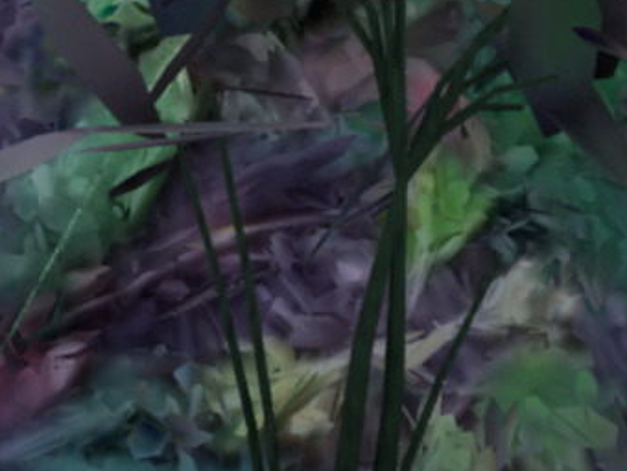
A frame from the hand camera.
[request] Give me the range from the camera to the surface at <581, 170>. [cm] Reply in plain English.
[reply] The surface at <581, 170> sits 29.5 centimetres from the camera.
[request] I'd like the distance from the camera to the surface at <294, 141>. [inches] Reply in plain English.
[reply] The surface at <294, 141> sits 11.8 inches from the camera.
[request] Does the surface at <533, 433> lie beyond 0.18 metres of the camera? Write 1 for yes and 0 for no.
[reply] 1
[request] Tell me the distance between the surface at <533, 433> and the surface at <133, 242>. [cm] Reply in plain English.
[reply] The surface at <533, 433> and the surface at <133, 242> are 10.5 centimetres apart.
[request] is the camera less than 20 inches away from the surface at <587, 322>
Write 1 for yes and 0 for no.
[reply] 1
